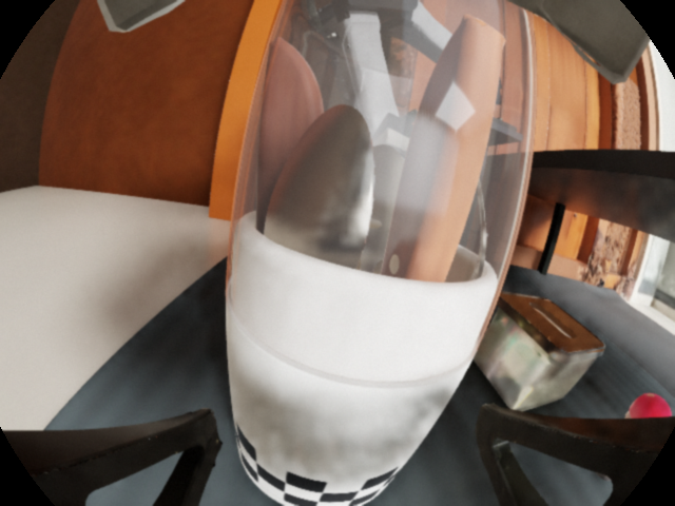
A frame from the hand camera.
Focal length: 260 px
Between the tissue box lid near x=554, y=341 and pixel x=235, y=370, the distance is 9.6 inches.
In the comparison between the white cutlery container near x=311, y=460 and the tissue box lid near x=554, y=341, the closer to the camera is the white cutlery container.
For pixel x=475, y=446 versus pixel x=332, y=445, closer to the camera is pixel x=332, y=445.
